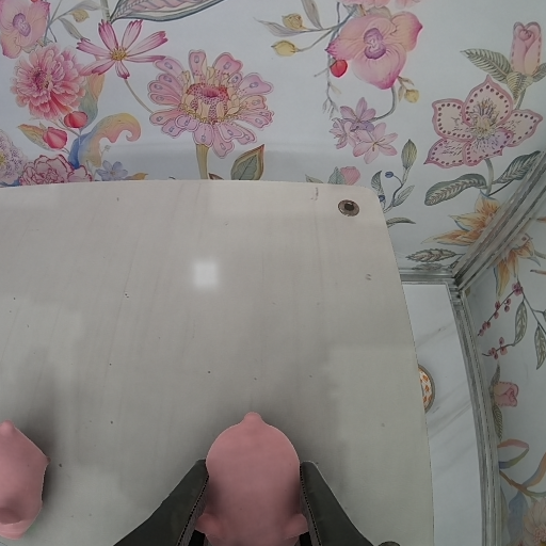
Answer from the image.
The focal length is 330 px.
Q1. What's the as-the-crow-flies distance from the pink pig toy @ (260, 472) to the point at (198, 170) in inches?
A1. I get 16.4 in.

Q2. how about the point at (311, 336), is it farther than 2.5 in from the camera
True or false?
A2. true

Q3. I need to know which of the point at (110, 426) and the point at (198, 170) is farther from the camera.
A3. Looks like the point at (198, 170).

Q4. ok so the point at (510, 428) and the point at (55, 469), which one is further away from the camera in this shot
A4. The point at (510, 428), I'd say.

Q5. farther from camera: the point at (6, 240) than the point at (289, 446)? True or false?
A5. true

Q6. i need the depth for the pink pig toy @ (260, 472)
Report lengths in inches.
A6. Roughly 3.0 in.

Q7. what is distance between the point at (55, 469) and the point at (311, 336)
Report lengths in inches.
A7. That's roughly 4.5 in.

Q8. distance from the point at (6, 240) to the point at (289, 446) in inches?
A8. That's roughly 7.1 in.

